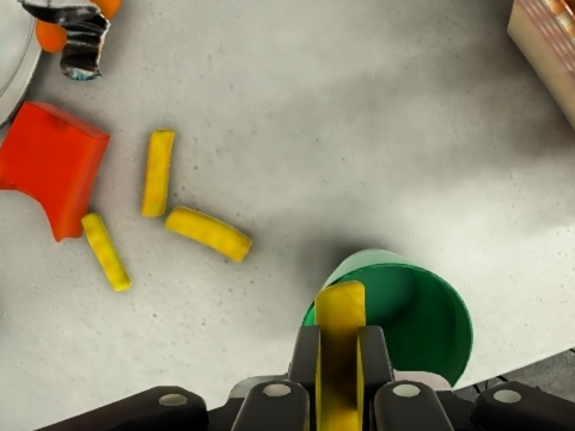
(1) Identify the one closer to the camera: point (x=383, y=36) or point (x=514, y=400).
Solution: point (x=514, y=400)
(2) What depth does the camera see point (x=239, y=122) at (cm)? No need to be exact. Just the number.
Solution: 26
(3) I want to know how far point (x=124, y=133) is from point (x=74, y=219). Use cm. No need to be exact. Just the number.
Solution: 6
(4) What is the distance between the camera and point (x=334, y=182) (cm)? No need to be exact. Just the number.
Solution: 26
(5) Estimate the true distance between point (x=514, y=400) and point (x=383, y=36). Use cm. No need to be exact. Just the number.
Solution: 22
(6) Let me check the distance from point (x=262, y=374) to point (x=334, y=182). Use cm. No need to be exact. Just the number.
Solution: 14
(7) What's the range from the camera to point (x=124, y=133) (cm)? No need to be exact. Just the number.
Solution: 27
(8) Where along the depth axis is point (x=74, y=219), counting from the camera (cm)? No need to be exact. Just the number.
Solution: 26
